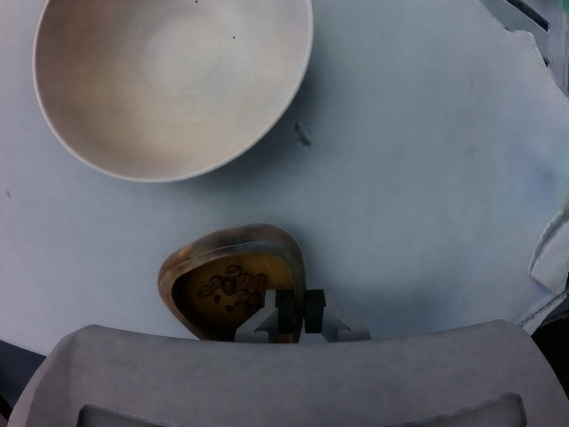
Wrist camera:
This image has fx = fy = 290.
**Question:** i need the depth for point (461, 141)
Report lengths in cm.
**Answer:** 17.4 cm

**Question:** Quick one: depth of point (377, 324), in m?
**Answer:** 0.226 m

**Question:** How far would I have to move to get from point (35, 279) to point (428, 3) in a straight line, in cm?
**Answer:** 36.1 cm

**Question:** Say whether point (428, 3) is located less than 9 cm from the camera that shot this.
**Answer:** no

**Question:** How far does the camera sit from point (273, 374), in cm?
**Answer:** 8.2 cm

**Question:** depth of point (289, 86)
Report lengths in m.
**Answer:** 0.100 m

